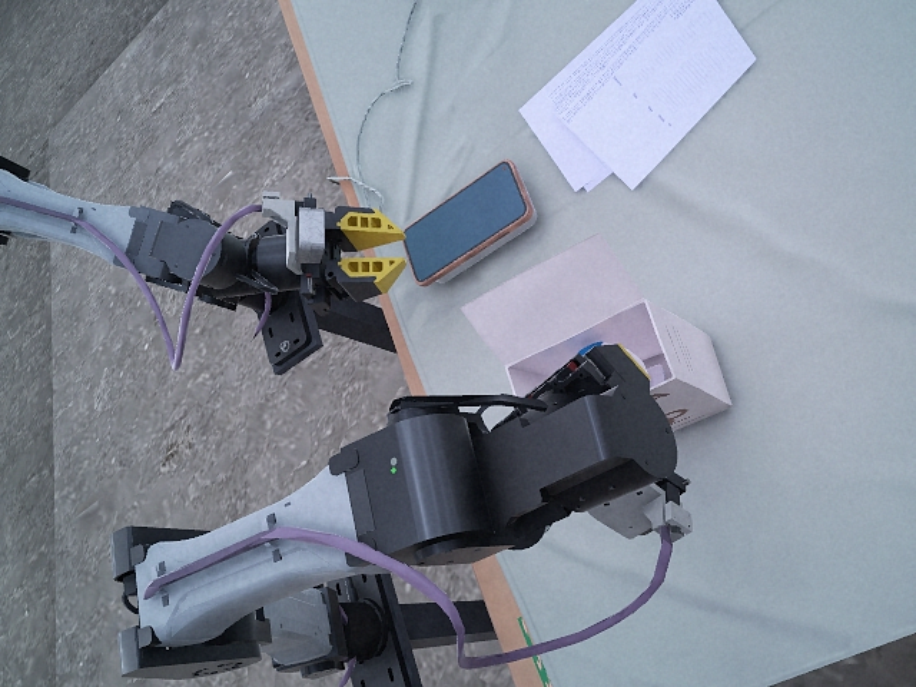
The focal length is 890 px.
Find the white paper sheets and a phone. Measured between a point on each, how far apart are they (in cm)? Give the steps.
White paper sheets: at (639, 72), depth: about 94.3 cm
Phone: at (493, 209), depth: about 97.2 cm
Difference across the image: about 20.9 cm
Depth difference = 97.2 - 94.3 = 2.9 cm
Total distance = sqrt(difference across the image^2 + depth difference^2) = sqrt(20.9^2 + 2.9^2) = 21.1 cm
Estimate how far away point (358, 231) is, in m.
0.873
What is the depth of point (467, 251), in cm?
98.1
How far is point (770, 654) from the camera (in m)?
0.764
